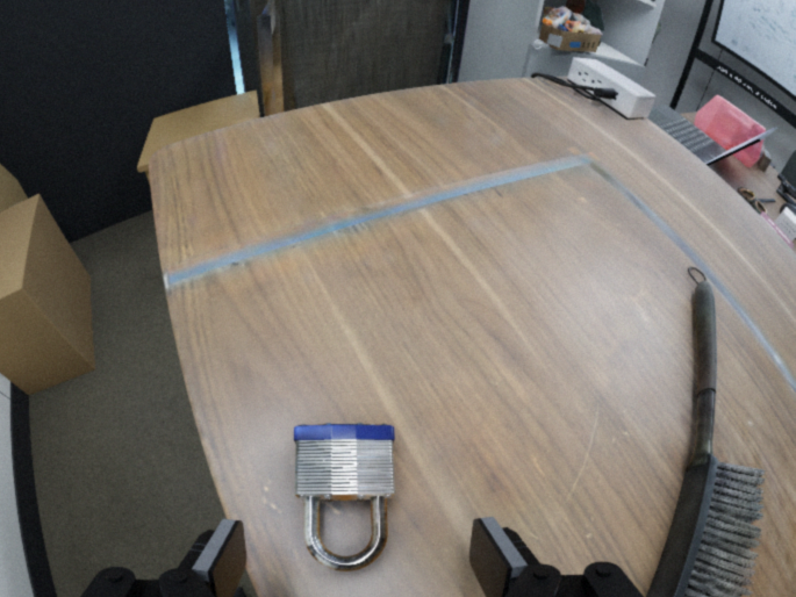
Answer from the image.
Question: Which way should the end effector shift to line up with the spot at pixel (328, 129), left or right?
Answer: Left, no doubt.

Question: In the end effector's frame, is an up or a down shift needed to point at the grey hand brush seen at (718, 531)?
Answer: Move down.

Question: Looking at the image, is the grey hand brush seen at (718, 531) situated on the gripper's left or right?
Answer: The answer is right.

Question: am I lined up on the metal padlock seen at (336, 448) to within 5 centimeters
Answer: Yep

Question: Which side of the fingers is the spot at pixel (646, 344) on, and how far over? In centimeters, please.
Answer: It comes to 22.5 centimeters right.

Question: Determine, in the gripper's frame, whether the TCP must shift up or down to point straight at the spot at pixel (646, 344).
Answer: The gripper should go up.

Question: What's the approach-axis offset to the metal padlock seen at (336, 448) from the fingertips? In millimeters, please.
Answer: About 54 millimeters along the axis.

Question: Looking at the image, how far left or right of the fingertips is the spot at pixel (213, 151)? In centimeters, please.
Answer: 14.9 centimeters left, more or less.

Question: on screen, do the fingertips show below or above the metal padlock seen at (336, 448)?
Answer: The fingertips appear below the metal padlock seen at (336, 448) in the picture.

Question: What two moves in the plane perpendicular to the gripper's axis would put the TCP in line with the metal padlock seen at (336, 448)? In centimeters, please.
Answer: Go 1.0 centimeters left and 1.9 centimeters up.

